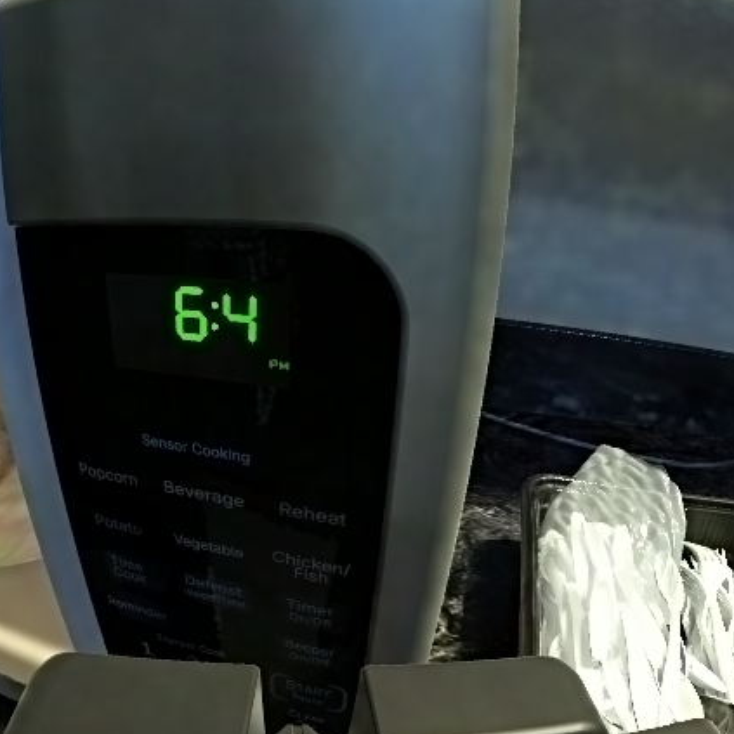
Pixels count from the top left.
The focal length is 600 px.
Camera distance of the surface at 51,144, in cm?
10.0 cm
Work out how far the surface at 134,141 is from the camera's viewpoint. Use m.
0.097 m
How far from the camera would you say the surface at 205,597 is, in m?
0.143 m
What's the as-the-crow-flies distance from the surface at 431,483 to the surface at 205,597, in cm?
7.2 cm
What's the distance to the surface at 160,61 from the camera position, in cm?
9.1 cm
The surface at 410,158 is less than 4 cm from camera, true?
No
